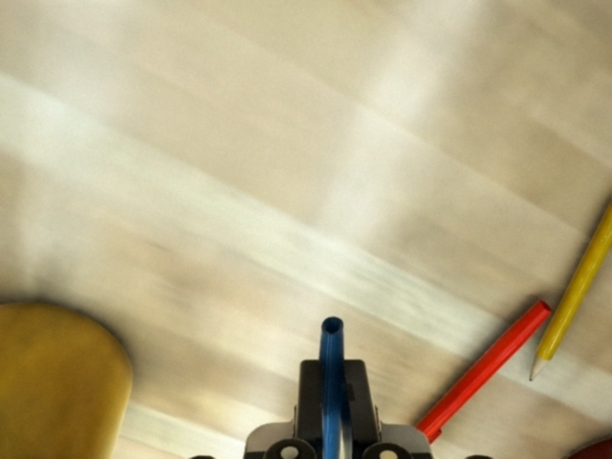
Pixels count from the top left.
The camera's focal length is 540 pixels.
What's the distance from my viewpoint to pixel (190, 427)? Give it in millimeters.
I'd estimate 280 mm.

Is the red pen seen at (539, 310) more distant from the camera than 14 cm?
Yes.

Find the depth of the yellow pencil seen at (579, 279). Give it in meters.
Roughly 0.226 m from the viewpoint.

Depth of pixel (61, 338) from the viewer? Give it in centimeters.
The camera is 22.2 cm from pixel (61, 338).

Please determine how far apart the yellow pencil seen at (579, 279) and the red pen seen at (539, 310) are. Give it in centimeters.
Roughly 2.0 cm.

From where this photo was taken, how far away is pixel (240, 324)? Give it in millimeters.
Looks like 245 mm.

